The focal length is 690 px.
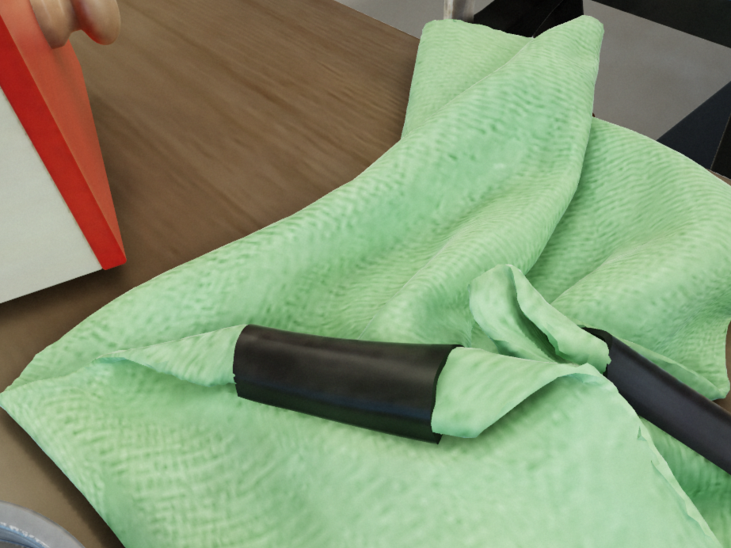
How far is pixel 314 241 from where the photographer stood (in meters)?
0.174

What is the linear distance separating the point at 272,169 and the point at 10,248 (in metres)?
0.083

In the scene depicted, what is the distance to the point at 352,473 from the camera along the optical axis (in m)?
0.121

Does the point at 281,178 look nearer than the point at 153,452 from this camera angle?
No

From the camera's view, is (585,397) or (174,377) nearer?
(585,397)

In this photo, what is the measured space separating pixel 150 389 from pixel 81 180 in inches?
2.08

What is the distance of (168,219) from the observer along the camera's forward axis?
0.698ft

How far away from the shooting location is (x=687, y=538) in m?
0.097

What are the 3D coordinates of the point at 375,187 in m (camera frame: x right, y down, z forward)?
(0.002, -0.023, 0.180)

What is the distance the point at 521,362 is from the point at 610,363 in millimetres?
20

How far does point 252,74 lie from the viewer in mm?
263

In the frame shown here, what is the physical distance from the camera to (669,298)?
149 millimetres

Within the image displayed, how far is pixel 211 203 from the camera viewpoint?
21.6 cm

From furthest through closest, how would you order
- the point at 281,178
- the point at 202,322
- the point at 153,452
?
the point at 281,178 > the point at 202,322 > the point at 153,452

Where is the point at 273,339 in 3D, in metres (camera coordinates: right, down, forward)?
(-0.019, 0.013, 0.139)

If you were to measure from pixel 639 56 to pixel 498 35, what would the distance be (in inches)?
57.38

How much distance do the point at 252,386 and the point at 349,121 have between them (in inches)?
4.93

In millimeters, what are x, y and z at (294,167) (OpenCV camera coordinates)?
(-23, -35, 224)

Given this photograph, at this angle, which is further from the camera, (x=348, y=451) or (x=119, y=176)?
(x=119, y=176)

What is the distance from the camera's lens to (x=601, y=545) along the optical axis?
102 mm

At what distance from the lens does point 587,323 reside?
14.6 cm

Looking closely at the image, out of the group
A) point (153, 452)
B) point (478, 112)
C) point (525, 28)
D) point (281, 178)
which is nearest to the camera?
point (153, 452)

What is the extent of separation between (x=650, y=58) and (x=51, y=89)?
5.179ft
